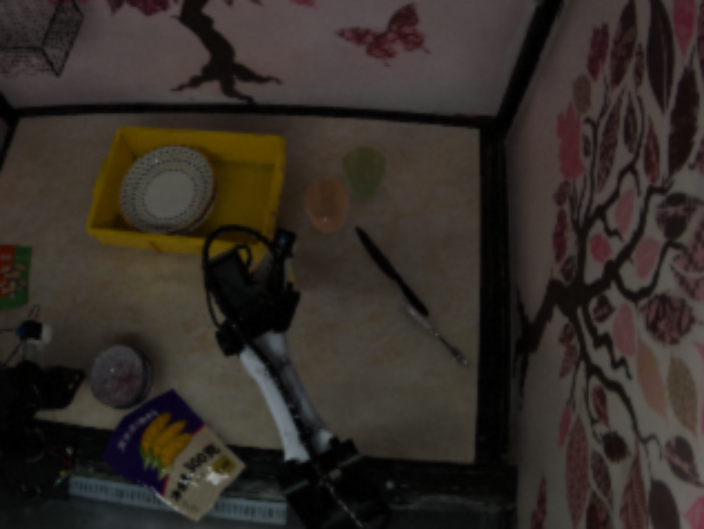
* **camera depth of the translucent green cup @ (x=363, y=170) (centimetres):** 120.6
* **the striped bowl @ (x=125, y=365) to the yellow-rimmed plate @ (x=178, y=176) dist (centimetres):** 39.6
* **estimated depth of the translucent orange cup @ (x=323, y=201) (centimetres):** 117.7
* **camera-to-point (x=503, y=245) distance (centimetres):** 122.4
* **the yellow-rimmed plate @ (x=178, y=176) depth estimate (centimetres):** 118.1
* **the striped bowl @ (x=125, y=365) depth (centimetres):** 104.0
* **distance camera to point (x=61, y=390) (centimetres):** 86.0
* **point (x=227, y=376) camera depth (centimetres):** 107.7
